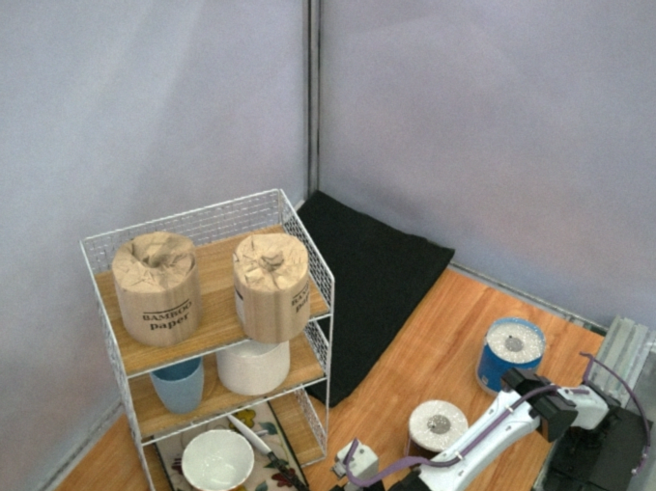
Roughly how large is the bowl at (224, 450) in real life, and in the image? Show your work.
Real size ≈ 11.9 cm
Opposite edges: (193, 486), (242, 437)
Size in pixels = √((242 − 193)² + (486 − 437)²) = 69 px
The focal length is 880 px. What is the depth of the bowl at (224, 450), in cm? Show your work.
Distance = focal length × real size / size in pixels = 880 × 11.9 / 69 = 151.8 cm
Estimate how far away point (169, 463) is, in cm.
149.8
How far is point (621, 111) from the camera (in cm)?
150.1
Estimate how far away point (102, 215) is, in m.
1.369
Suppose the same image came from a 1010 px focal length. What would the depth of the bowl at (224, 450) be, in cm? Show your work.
Distance = focal length × real size / size in pixels = 1010 × 11.9 / 69 = 174.2 cm
